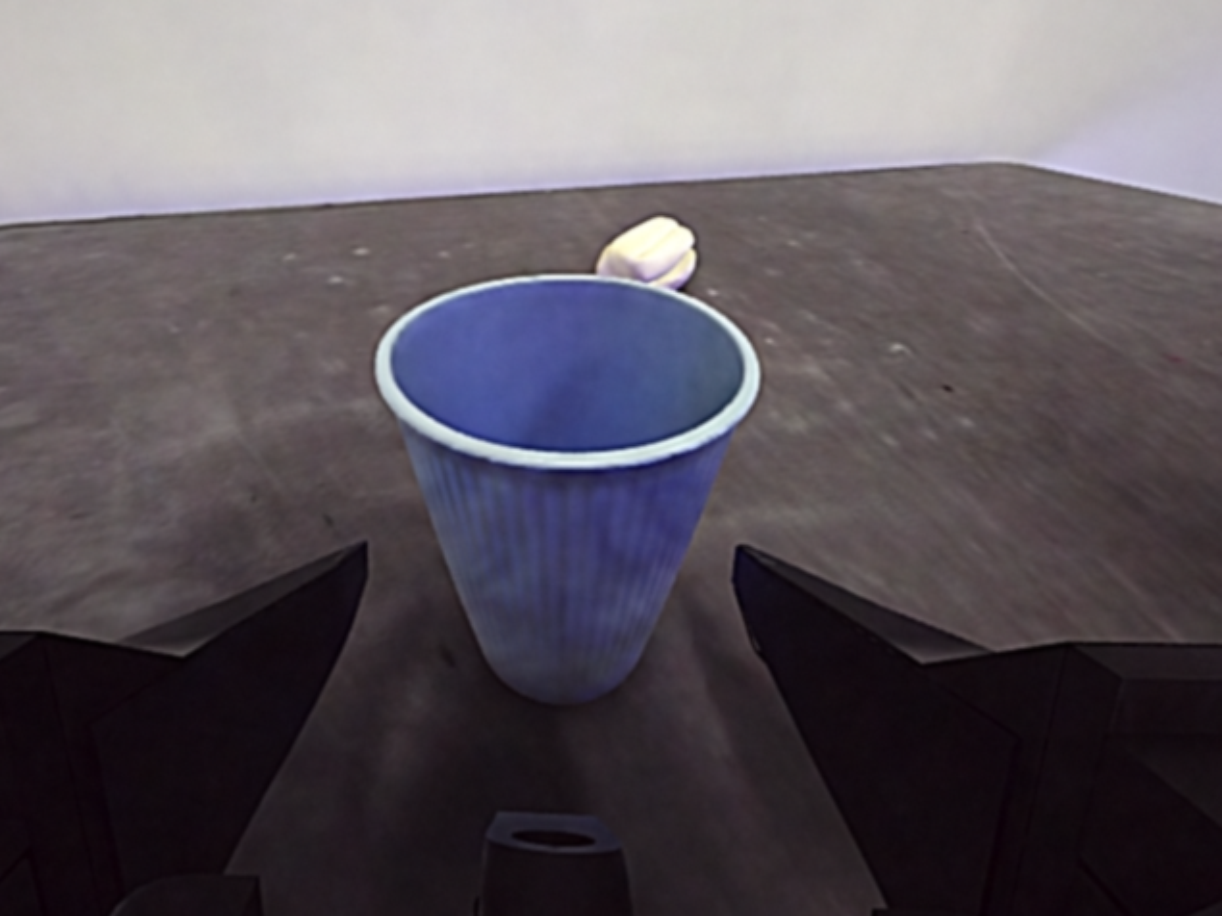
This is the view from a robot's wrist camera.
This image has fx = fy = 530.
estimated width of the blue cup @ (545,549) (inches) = 2.7
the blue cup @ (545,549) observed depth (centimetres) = 10.4
